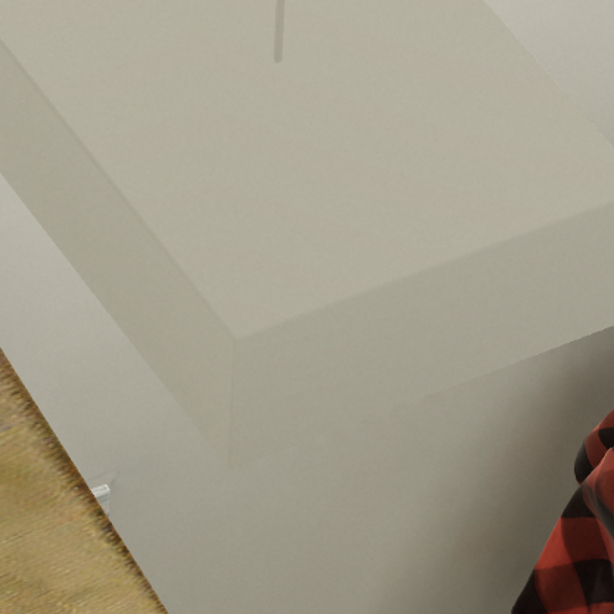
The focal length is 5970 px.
the point at (521,514) range from camera = 5.3 m
distance camera to the point at (592,555) = 4.9 m
the point at (491,440) distance from lens = 5.2 m
range to the point at (13,613) = 4.4 m
camera depth of the point at (448,542) = 5.2 m
